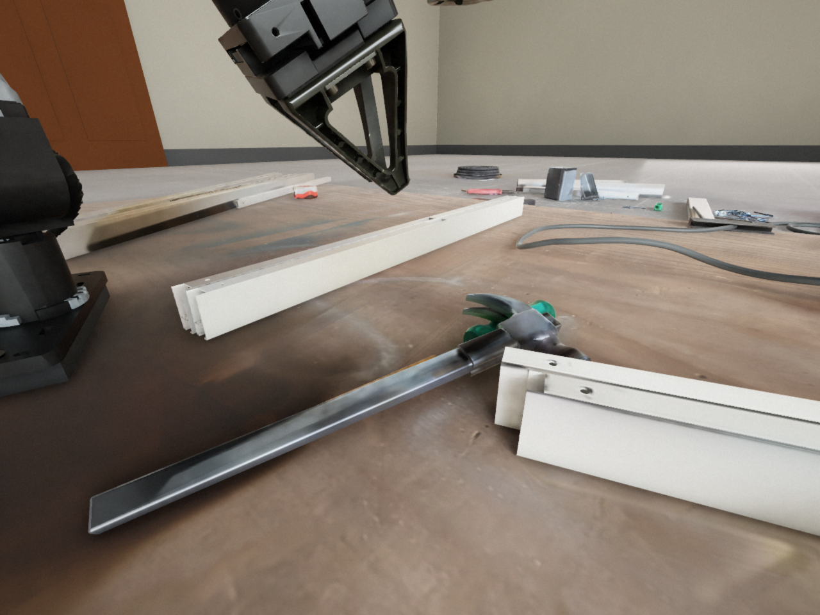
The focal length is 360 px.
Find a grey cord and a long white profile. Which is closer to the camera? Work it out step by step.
Grey cord: at (635, 240), depth ≈ 43.3 cm
Long white profile: at (752, 470), depth ≈ 15.3 cm
Compare the depths: 15.3 < 43.3
Closer to the camera: long white profile
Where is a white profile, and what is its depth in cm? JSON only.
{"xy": [365, 260], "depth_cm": 44.2}
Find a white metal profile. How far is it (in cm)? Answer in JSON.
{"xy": [514, 373], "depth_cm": 19.7}
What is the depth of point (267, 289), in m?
0.34
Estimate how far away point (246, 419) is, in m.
0.22
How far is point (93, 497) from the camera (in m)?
0.16
